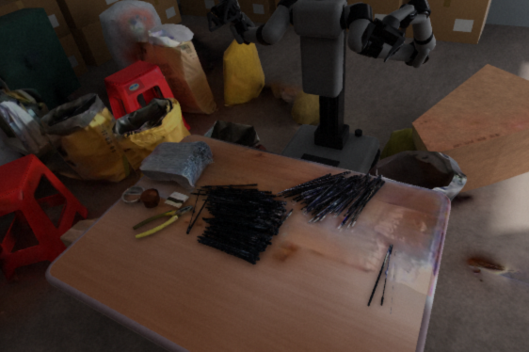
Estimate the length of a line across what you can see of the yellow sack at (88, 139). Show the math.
True size: about 54.8 cm
Edges: (66, 102), (114, 182)
Apparent size = sqrt((114 - 66)^2 + (182 - 102)^2) = 93 px
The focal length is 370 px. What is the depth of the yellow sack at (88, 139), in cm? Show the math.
Distance from the camera = focal length * true size / apparent size = 370 * 54.8 / 93 = 218.0 cm
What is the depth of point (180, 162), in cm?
122.0
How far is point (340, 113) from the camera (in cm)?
185.1
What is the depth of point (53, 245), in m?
1.70
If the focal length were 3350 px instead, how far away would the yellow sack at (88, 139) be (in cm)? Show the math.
Distance from the camera = focal length * true size / apparent size = 3350 * 54.8 / 93 = 1974.0 cm
